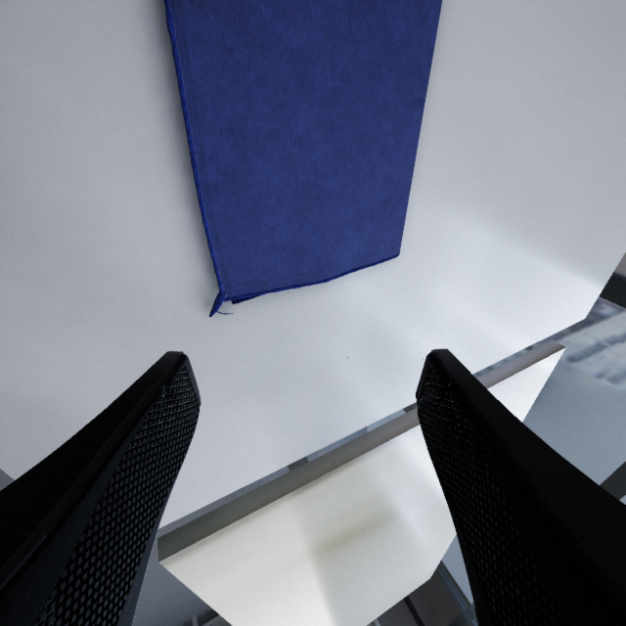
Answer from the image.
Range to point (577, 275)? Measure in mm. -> around 430 mm
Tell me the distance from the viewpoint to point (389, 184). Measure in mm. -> around 211 mm
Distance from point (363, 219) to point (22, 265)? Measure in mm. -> around 189 mm
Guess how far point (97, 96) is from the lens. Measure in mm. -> around 130 mm
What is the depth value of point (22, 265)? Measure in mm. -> around 149 mm
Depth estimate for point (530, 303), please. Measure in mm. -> around 412 mm
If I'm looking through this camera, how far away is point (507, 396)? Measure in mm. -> around 571 mm
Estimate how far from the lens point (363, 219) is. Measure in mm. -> around 214 mm
